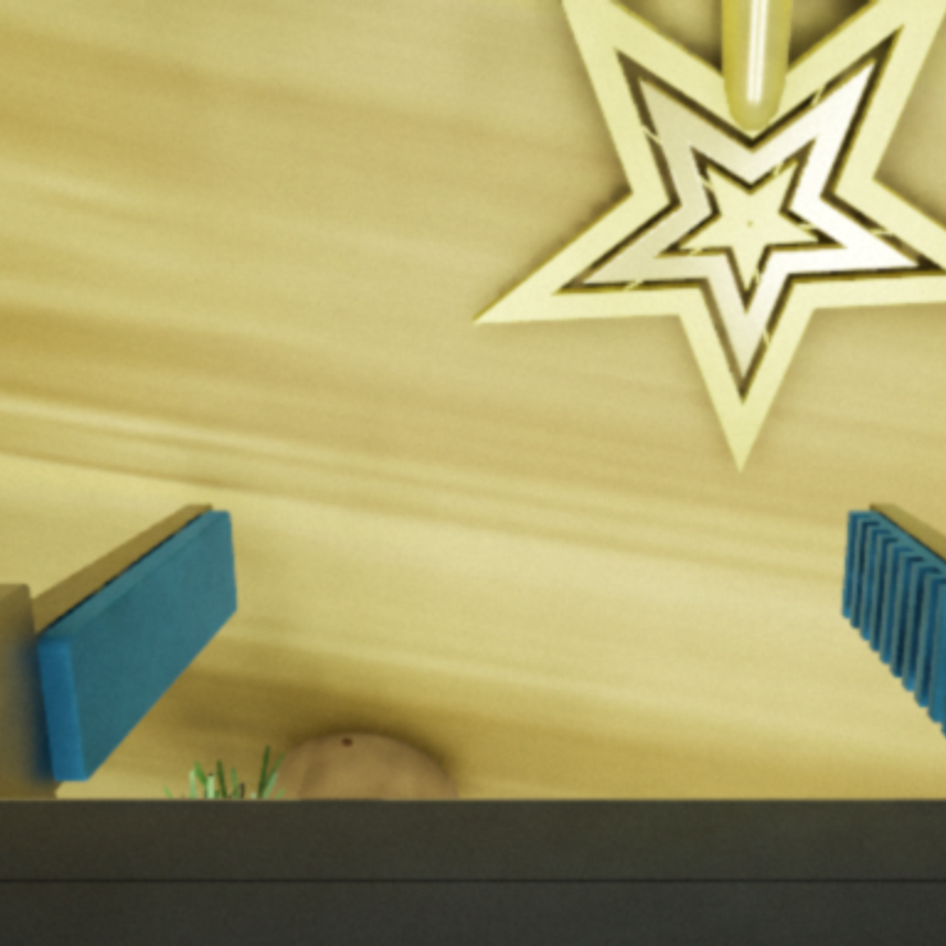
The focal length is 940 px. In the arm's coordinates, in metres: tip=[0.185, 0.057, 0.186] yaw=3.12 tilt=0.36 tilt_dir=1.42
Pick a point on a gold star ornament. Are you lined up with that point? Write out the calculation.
Gold star ornament: at (769, 92)
Where the gripper would land: (564, 264)
Error right in the image: about 0.046 m
Error up in the image: about 0.044 m
Image right, in the arm's axes = (cos(yaw), sin(yaw)) = (cos(3.12), sin(3.12)) = (-1.000, 0.022)
Image up, in the arm's axes = (-sin(yaw), cos(yaw)) = (-0.022, -1.000)
Move = error right * image right + error up * image up = 0.046 * (-1.000, 0.022) + 0.044 * (-0.022, -1.000) = (-0.047, -0.043) m
New position = tip + move = (0.185, 0.057) + (-0.047, -0.043) = (0.138, 0.014) m
Length of the move = sqrt((-0.047)^2 + (-0.043)^2) = 0.064 m
Lined up (within 0.02 m)? 0.064 >= 0.02, so no
